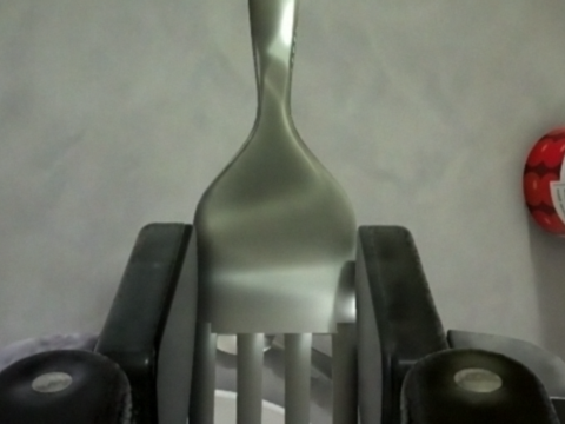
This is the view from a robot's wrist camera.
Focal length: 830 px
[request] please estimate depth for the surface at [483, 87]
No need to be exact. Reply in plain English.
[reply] 39 centimetres, roughly.
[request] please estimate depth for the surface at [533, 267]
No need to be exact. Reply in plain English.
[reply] 40 centimetres, roughly.
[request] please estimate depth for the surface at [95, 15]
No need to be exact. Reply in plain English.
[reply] 33 centimetres, roughly.
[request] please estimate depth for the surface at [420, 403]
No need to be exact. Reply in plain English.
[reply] 6 centimetres, roughly.
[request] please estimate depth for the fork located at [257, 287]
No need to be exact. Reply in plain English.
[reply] 11 centimetres, roughly.
